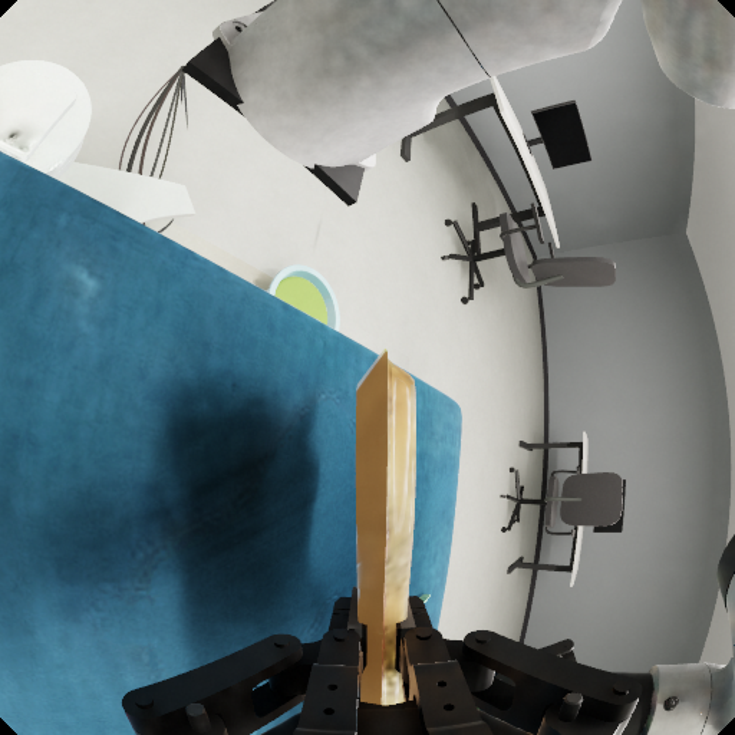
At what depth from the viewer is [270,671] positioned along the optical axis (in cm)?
6.9

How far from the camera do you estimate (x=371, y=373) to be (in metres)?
0.099

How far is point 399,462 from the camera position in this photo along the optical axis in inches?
3.76

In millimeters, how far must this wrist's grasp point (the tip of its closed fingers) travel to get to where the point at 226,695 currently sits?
80

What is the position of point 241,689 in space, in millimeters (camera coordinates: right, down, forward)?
(-33, 85, 60)

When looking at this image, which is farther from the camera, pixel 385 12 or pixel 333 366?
pixel 333 366

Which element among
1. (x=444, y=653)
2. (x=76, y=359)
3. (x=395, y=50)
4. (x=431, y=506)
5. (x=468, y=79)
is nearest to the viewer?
(x=444, y=653)

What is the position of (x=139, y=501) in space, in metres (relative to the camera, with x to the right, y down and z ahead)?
(-0.100, 0.059, 0.124)

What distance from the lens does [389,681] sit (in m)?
0.088

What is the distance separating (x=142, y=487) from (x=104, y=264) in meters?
0.100

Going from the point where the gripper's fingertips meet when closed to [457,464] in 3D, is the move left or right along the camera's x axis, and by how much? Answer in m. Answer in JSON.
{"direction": "right", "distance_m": 0.097}

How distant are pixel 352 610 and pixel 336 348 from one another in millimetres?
167

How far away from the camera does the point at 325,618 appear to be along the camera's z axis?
0.651 feet

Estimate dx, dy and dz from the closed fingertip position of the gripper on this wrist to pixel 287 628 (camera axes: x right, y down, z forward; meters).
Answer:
(-0.055, 0.061, 0.051)

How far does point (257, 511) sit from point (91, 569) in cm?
9.5

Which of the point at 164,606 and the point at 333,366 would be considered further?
the point at 333,366

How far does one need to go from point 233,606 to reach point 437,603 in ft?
0.875

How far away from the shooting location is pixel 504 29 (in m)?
0.112

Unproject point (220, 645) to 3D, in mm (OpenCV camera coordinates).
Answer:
(-80, 151, 136)

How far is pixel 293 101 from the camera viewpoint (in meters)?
0.171

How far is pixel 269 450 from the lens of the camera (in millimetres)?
185

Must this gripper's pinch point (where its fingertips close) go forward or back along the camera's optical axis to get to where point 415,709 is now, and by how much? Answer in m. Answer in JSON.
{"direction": "back", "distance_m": 0.068}

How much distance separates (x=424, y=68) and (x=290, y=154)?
0.353ft

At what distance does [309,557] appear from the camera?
0.197 metres

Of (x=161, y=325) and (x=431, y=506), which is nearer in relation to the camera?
(x=161, y=325)

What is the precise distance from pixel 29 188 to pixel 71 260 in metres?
0.043

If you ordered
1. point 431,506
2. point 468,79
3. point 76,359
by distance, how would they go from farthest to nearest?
point 431,506 > point 468,79 > point 76,359
